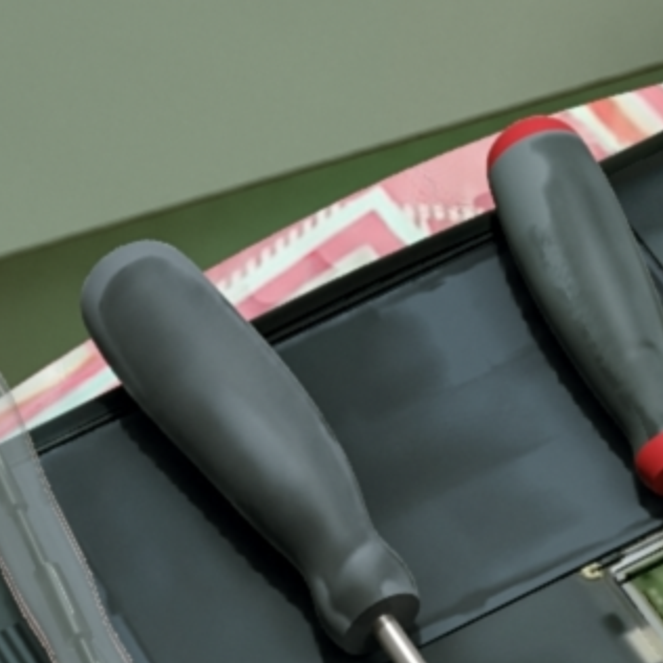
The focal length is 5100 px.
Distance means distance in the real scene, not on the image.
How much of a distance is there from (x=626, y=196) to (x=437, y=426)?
73 millimetres

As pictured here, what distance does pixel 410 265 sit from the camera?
1.09 meters

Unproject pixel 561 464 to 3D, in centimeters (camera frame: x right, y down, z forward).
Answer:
(4.8, 2.8, 105.9)

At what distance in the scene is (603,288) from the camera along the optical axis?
3.472 ft

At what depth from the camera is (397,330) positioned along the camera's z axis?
42.65 inches

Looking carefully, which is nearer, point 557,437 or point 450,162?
point 557,437

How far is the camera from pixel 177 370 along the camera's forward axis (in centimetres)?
105.0

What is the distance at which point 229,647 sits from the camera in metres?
1.03

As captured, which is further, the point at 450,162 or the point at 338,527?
the point at 450,162

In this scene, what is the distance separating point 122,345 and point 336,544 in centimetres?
6.9

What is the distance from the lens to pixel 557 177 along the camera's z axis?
1074 millimetres

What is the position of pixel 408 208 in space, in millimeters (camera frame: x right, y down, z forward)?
(17, -28, 1146)

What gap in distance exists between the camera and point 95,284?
3.501 feet

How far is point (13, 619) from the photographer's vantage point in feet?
3.42

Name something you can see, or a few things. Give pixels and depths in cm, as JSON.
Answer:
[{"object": "dark grey handled screwdriver", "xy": [141, 303], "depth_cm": 105.9}]

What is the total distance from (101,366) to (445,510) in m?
0.11

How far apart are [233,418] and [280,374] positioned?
1.5 centimetres
